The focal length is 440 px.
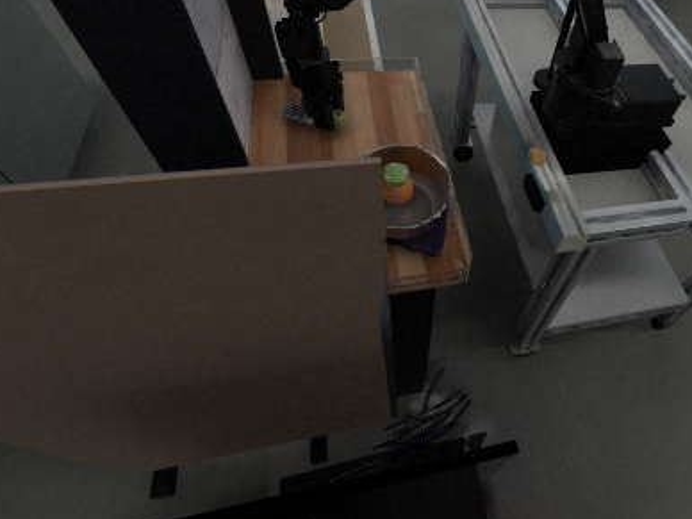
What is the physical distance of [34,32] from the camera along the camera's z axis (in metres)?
1.271

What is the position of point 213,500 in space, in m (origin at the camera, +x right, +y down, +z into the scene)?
(-0.206, 0.429, 0.919)

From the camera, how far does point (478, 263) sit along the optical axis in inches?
43.02

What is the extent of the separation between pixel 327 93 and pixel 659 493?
958 millimetres

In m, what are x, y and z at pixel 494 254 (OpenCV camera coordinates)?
(0.407, -0.017, 1.100)

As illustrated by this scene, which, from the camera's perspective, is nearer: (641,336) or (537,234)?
(537,234)

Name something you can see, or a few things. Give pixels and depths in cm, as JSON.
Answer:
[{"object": "purple cloth", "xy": [430, 241], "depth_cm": 51.4}]

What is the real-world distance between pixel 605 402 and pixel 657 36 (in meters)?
0.803

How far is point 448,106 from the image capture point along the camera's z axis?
1.419 meters

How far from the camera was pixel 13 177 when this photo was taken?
115.1 centimetres

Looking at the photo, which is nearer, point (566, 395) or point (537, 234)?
point (537, 234)

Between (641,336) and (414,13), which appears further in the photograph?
(414,13)

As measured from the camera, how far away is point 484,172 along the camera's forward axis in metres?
1.251

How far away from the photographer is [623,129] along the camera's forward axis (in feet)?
1.852

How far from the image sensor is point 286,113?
2.172 ft

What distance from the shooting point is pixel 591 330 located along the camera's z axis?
951 mm

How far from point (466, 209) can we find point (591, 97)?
69.9cm

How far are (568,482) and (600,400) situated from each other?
18.8 cm
